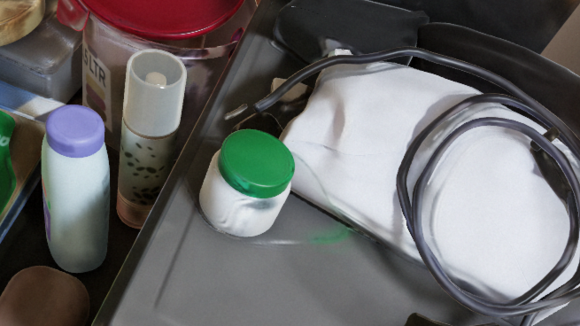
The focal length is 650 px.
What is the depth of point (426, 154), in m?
0.444
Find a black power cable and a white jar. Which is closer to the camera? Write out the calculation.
Black power cable: at (547, 157), depth ~ 45.7 cm
White jar: at (223, 207), depth ~ 37.9 cm
Compare the depths: 37.9 < 45.7
Closer to the camera: white jar
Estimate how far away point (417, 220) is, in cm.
40.9
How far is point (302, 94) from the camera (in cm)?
47.1
